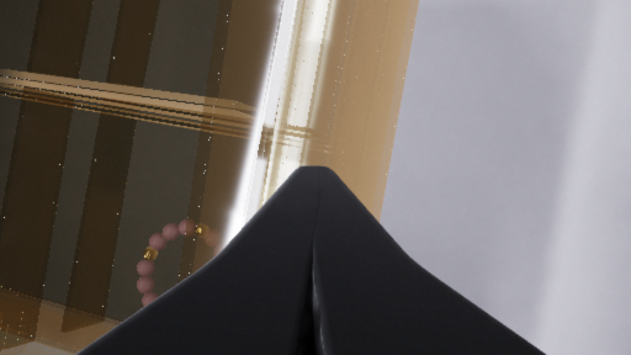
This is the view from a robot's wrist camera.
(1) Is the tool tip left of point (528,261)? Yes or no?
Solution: yes
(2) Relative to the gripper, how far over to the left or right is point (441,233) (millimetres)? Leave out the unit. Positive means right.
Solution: 35
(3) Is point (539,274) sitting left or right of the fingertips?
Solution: right
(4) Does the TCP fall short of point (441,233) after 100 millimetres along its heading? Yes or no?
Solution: no
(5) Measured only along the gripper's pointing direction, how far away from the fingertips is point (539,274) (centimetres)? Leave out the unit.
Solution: 5.9
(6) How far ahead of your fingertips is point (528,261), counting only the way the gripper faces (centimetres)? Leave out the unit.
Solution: 6.2
